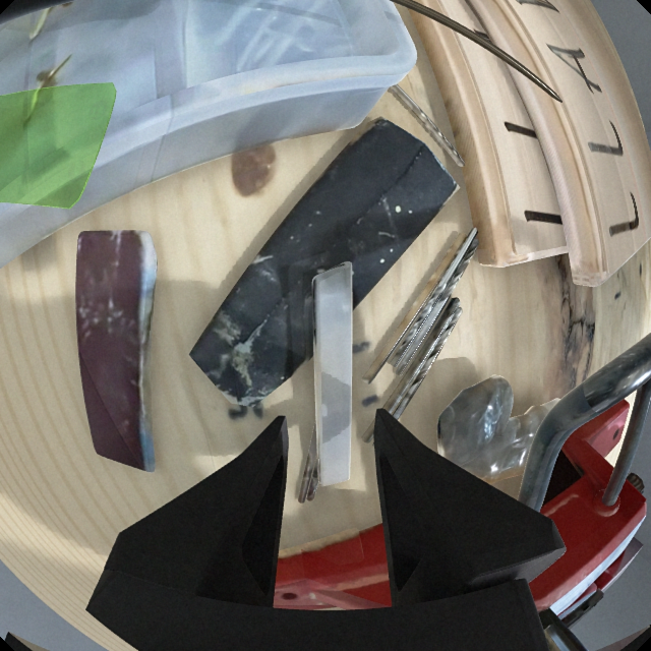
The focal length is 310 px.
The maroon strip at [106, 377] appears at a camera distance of 10 centimetres.
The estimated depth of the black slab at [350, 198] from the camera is 10 centimetres.
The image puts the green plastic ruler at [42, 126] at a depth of 4 centimetres.
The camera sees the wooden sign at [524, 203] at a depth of 10 centimetres.
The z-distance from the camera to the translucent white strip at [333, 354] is 11 centimetres.
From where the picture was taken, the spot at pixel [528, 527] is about 4 centimetres away.
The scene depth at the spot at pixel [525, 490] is 7 centimetres.
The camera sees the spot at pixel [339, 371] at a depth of 11 centimetres.
